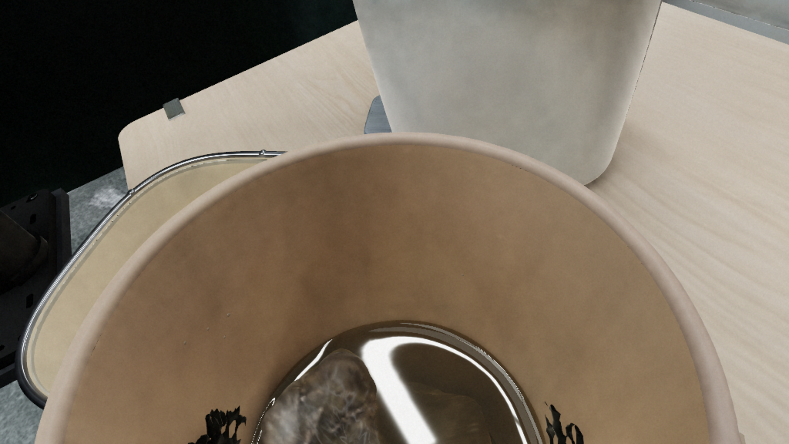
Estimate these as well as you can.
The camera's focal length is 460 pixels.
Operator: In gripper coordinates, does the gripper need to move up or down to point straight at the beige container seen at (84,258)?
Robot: down
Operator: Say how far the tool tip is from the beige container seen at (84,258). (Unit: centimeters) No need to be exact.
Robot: 20
